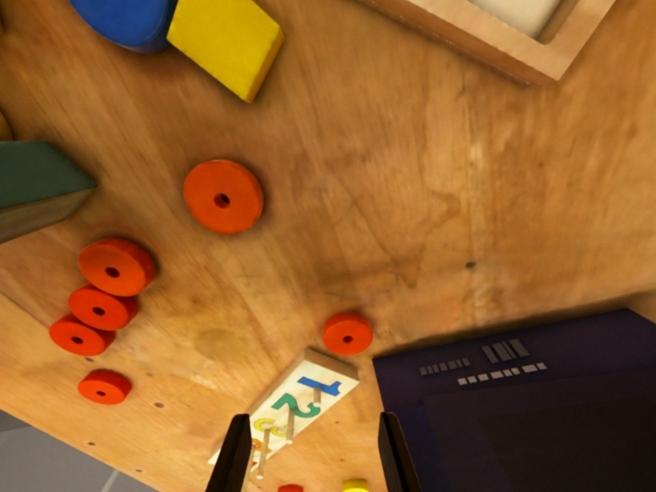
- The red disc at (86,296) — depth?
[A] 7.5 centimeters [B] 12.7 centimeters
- [B]
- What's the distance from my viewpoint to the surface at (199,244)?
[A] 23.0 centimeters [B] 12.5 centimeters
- [B]
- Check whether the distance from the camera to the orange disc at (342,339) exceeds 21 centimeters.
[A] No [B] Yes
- [A]
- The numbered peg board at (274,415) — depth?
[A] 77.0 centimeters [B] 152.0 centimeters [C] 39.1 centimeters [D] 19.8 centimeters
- [D]
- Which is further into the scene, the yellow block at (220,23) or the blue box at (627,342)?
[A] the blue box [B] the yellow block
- [A]
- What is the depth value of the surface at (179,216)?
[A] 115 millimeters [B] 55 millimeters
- [A]
